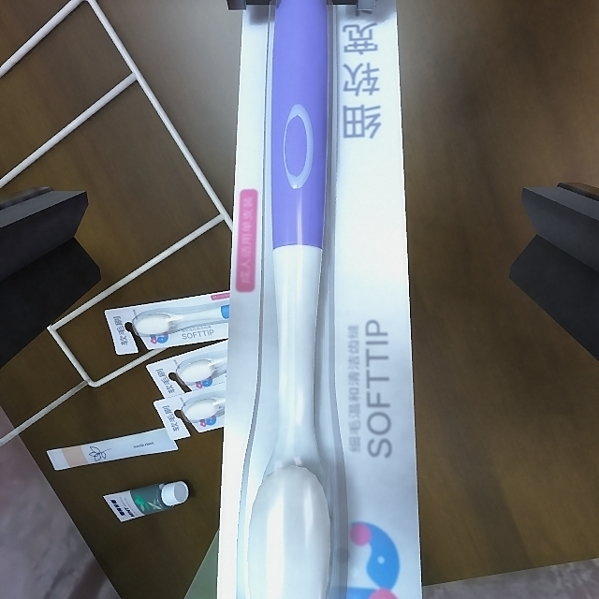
estimated 3D distance, the spot at (114,279) to the toothbrush packet at pixel (207,372) = 11.5 centimetres.
farther item, the toothbrush packet at pixel (207,372) vs the small white green toothpaste tube at pixel (135,502) = The small white green toothpaste tube.
the spot at (98,86) distance to camera = 38.2 centimetres.
the spot at (114,279) distance from lens = 43.3 centimetres.
straight-line distance the spot at (175,162) to the white strip packet at pixel (151,445) = 26.5 centimetres.
the white strip packet at pixel (151,445) z distance from camera = 47.9 centimetres.
the white wire rack at pixel (49,143) distance to camera = 40.0 centimetres.
the spot at (175,162) camera depth = 38.9 centimetres.
